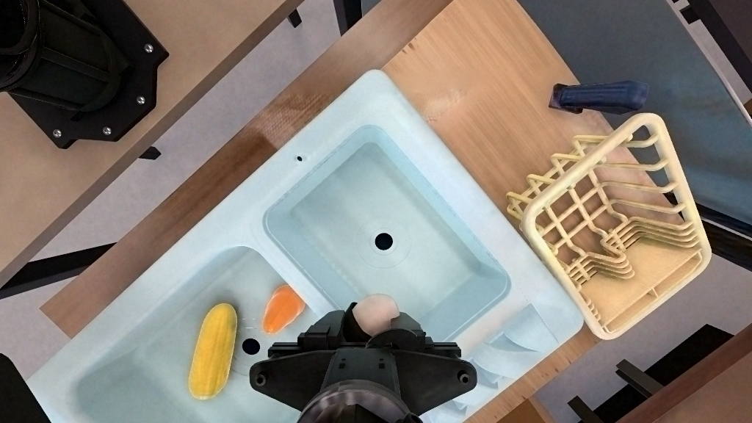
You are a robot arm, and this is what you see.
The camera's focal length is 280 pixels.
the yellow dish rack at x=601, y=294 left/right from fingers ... right by 23 centimeters
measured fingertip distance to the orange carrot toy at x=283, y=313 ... 8 centimeters
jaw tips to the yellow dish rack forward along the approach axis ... 9 centimeters
